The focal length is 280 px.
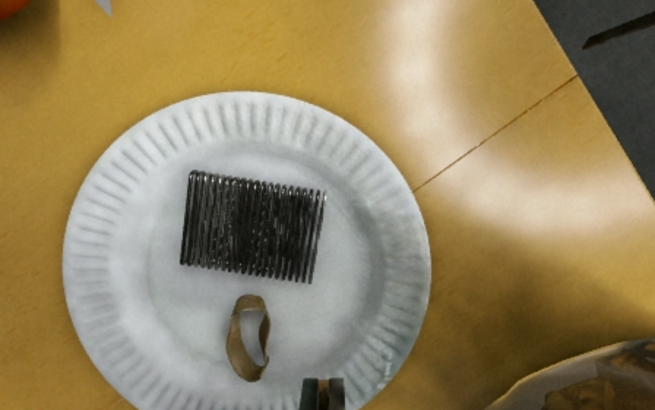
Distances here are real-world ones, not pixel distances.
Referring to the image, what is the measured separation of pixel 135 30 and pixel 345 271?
199 mm

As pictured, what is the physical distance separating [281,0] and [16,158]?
193 millimetres

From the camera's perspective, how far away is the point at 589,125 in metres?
0.174

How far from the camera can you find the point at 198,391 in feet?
0.670

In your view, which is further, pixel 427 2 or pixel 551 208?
pixel 551 208

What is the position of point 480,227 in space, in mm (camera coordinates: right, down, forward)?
(102, 12, 190)

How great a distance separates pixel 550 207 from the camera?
7.33 inches

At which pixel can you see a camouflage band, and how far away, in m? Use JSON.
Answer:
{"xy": [250, 302], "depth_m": 0.188}

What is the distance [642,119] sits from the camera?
88.2 centimetres

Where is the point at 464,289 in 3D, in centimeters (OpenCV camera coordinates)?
(9.3, 5.4, 20.0)

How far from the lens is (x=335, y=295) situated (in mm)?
200

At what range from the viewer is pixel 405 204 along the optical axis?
0.567 ft

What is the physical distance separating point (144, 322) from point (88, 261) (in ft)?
0.173

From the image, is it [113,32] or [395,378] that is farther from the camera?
[395,378]

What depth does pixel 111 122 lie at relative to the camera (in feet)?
0.570

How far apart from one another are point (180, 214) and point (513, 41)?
0.236 m

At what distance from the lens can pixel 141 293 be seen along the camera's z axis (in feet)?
0.649

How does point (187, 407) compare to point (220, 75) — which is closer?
point (220, 75)
